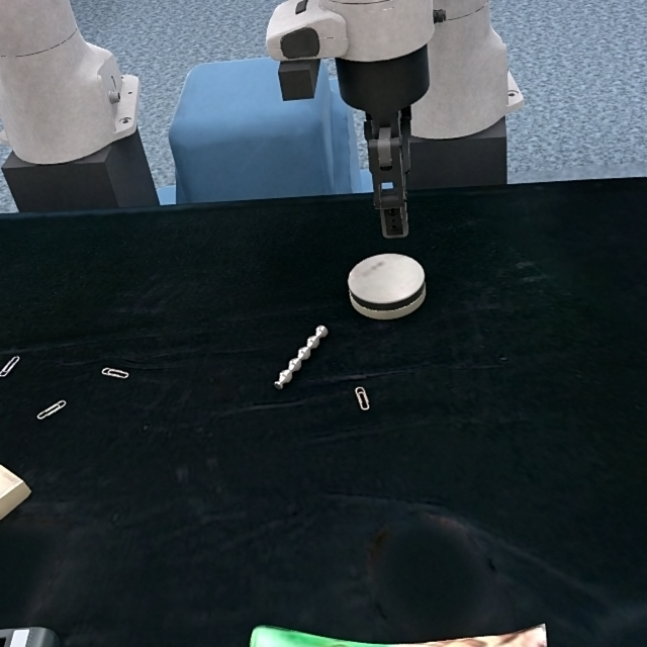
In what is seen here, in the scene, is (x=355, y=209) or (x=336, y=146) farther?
(x=336, y=146)

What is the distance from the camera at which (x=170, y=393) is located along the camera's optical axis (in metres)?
0.874

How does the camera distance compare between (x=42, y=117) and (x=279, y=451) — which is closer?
(x=279, y=451)

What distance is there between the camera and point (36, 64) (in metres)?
1.144

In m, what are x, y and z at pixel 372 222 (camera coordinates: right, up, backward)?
(0.053, 0.108, -1.031)

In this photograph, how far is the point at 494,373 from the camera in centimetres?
83.9

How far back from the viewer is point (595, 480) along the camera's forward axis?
73.9cm

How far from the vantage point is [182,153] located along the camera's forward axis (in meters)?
1.249

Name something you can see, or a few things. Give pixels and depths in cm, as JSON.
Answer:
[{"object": "white round tin cover", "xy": [365, 284], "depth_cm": 91.5}]

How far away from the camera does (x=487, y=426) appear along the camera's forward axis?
79.5cm

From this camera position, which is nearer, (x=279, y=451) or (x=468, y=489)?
(x=468, y=489)

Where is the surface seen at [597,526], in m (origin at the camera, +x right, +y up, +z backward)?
(0.203, -0.150, -0.709)

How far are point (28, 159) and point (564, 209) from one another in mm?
674

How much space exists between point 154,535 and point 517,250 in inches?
18.02

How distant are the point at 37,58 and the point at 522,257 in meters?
0.622

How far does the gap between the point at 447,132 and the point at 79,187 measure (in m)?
0.477

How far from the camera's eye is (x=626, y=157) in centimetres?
229.0

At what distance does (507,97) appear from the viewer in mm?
1151
